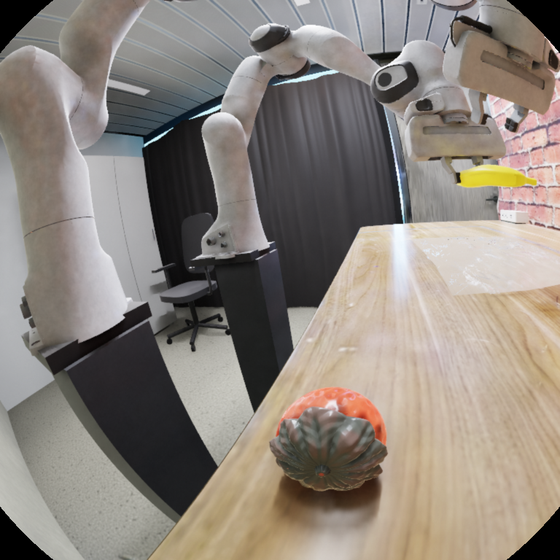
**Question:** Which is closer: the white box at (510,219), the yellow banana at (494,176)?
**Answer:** Closer: the yellow banana

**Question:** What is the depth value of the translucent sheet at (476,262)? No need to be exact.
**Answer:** I'd say 30 cm.

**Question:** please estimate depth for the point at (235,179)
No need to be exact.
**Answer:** The point at (235,179) sits about 61 cm away.

